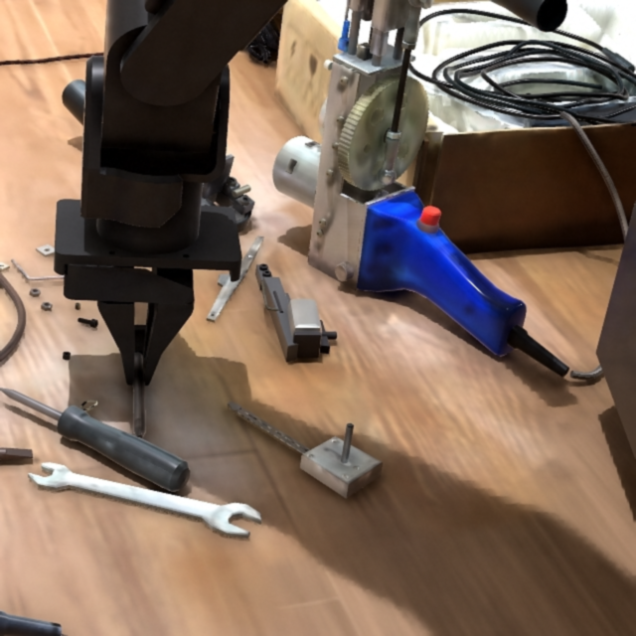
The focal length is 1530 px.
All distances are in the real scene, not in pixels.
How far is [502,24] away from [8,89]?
0.41 meters

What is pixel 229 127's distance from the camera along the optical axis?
1237 millimetres

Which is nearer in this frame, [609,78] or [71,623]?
[71,623]

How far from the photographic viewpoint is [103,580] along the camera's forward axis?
0.76 meters

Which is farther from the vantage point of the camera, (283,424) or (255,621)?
(283,424)

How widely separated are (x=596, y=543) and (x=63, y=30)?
0.76 metres

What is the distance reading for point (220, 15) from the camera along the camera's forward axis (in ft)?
2.36

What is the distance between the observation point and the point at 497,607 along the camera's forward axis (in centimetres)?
77.9

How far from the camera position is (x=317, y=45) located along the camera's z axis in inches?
47.04

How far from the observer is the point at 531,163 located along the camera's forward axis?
1.08 meters

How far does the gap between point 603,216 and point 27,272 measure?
0.42 m

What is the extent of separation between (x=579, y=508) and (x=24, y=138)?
54.3 centimetres

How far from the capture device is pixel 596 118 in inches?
42.94

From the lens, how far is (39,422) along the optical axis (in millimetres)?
863

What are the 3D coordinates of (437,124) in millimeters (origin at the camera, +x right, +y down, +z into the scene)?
(85, -137, 1084)

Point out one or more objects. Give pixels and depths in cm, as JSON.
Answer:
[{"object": "coiled black cable", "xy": [486, 98], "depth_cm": 109.4}, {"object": "screwdriver", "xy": [161, 470], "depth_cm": 81.6}, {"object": "open end wrench", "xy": [112, 490], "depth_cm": 81.4}, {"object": "power cable", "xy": [580, 131], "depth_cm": 107.3}, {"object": "tufting gun", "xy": [358, 134], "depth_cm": 97.6}]

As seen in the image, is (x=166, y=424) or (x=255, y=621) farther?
(x=166, y=424)

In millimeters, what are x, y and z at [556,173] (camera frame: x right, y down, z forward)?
(169, -103, 1090)
